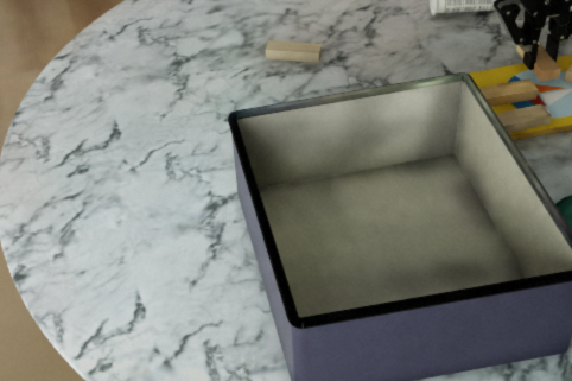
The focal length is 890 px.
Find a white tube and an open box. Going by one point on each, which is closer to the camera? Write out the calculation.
White tube: at (478, 2), depth ≈ 126.1 cm
Open box: at (423, 189), depth ≈ 100.4 cm
Compare the depths: 100.4 < 126.1
Answer: open box
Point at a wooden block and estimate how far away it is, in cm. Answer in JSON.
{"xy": [551, 71], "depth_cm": 110.6}
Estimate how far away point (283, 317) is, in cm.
79.4
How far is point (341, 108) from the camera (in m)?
0.97
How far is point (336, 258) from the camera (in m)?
0.93
